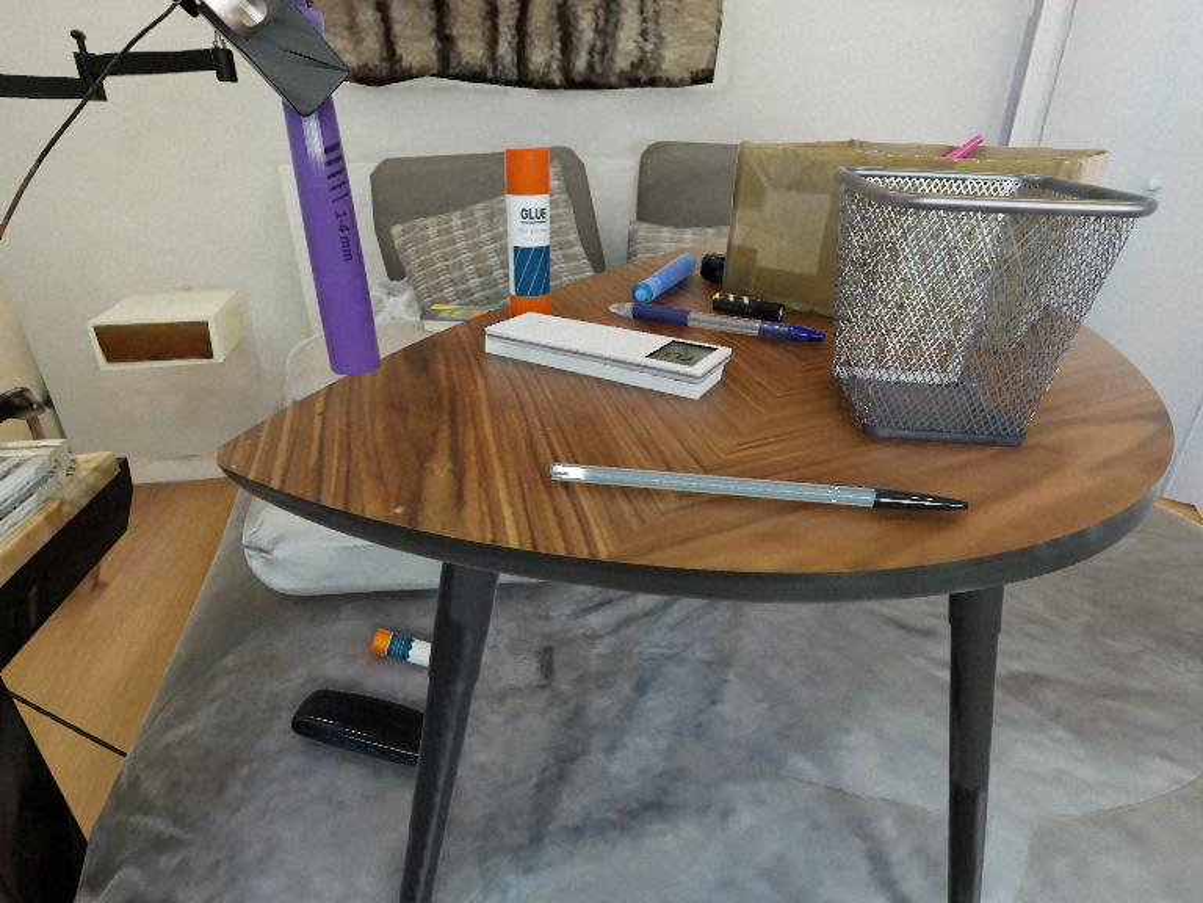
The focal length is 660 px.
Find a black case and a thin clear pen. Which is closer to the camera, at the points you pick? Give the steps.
Black case: at (350, 728), depth ≈ 66.4 cm
Thin clear pen: at (766, 488), depth ≈ 23.5 cm
Comparison: 23.5 < 66.4
Closer to the camera: thin clear pen
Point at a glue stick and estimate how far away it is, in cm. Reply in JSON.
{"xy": [534, 278], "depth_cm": 42.2}
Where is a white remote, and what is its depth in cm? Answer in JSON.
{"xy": [523, 328], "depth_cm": 36.8}
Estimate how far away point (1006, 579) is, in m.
0.23
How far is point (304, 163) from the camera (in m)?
0.22
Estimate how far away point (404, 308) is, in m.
1.75
